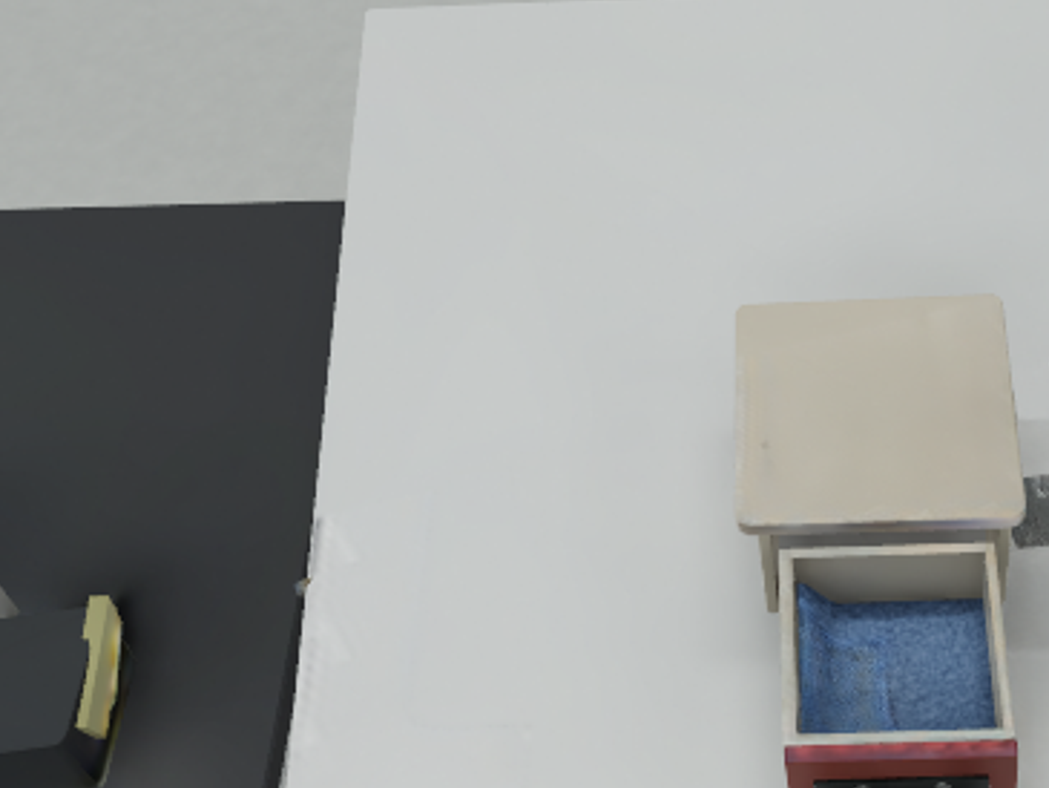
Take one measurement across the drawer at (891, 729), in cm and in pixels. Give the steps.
Physical size ≈ 11.4 cm
Opposite edges: (781, 736), (1014, 722)
Size in pixels = √((1014 − 781)² + (736 − 722)²) = 233 px
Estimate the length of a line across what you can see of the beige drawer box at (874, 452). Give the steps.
Physical size ≈ 15.0 cm
Opposite edges: (735, 458), (1020, 447)
Size in pixels = √((1020 − 735)² + (458 − 447)²) = 285 px
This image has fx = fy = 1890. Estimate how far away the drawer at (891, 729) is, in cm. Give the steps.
Depth = focal length × physical size / size in pixels = 1890 × 11.4 / 233 = 92.5 cm
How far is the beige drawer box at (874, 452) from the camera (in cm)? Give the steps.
Depth = focal length × physical size / size in pixels = 1890 × 15.0 / 285 = 99.5 cm
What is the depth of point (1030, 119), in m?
1.278
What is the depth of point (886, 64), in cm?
131.4
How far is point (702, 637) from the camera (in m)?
1.061
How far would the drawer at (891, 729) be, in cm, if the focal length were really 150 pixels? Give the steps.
Depth = focal length × physical size / size in pixels = 150 × 11.4 / 233 = 7.3 cm
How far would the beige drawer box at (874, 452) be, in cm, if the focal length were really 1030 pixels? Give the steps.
Depth = focal length × physical size / size in pixels = 1030 × 15.0 / 285 = 54.2 cm
